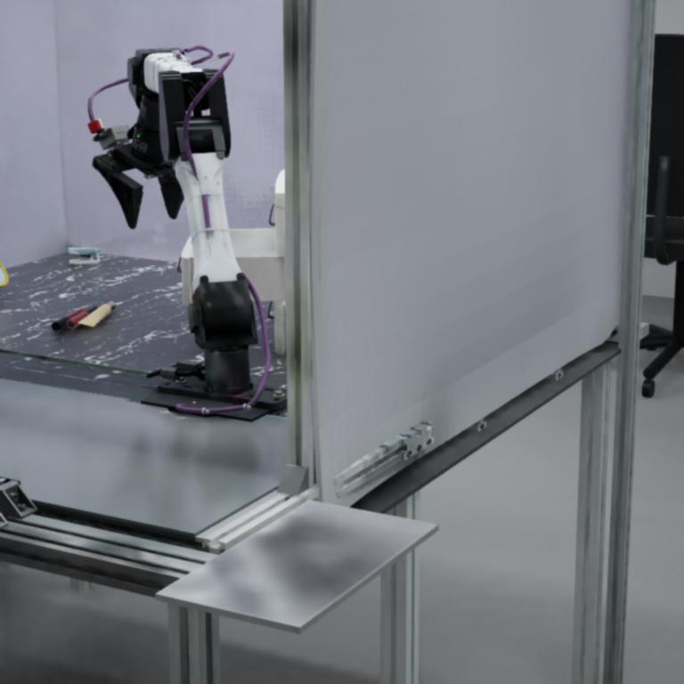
estimated 3D distance, point 442,619 to point 284,673: 0.41 metres
sensor-to-small stapler at 95,255 distance: 3.07 metres
distance point 291,217 to the small stapler at 95,255: 1.40 metres
distance between point 294,472 and point 344,620: 1.51 metres
true distance point 150,417 to point 559,327: 0.74 metres
depth at point 344,620: 3.25 metres
